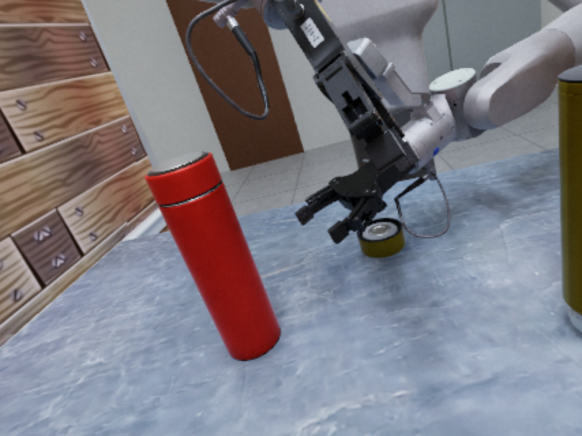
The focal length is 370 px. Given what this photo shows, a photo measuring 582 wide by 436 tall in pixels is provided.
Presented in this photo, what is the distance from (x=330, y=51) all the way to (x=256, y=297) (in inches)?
10.13

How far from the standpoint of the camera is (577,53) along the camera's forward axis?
47.7cm

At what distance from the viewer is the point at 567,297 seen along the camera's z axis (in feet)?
1.006

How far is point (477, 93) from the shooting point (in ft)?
1.419

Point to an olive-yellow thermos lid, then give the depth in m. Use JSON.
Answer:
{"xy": [386, 244], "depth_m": 0.499}

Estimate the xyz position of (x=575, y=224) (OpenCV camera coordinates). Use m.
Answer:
(0.214, 0.005, 0.268)

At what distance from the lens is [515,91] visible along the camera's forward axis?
0.435 metres

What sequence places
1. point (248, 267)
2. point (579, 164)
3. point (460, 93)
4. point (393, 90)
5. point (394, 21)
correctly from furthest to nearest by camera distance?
point (394, 21) → point (460, 93) → point (393, 90) → point (248, 267) → point (579, 164)

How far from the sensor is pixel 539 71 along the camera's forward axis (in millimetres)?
441

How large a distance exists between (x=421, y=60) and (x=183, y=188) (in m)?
0.555

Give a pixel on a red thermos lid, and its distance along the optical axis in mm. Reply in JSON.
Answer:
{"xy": [169, 177], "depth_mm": 330}

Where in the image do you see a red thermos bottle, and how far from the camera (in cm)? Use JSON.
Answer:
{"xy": [248, 334], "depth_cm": 40.2}

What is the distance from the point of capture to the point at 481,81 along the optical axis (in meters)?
0.441

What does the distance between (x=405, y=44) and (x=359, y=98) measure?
1.756 feet

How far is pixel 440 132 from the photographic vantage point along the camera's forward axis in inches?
17.78

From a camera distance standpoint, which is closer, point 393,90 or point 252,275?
point 252,275

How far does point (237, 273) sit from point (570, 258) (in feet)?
0.959

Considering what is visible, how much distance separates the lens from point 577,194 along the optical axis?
0.845 ft

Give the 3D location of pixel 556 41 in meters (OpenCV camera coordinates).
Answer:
(0.353, -0.235, 0.467)
